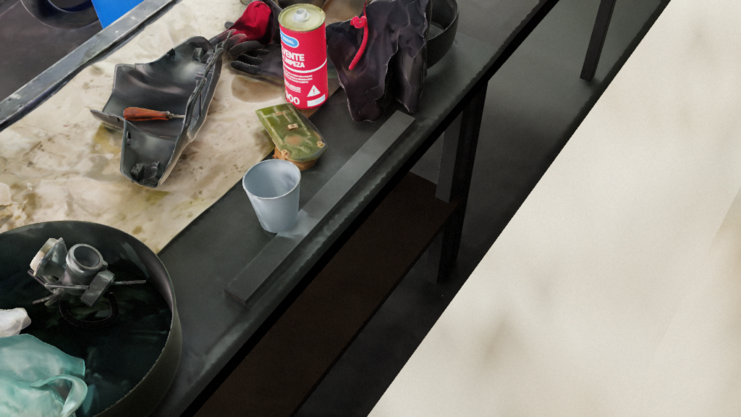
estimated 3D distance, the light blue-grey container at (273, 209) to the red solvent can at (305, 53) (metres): 0.34
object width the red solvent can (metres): 0.08
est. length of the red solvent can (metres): 0.20
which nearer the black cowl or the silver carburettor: silver carburettor
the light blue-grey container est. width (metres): 0.09
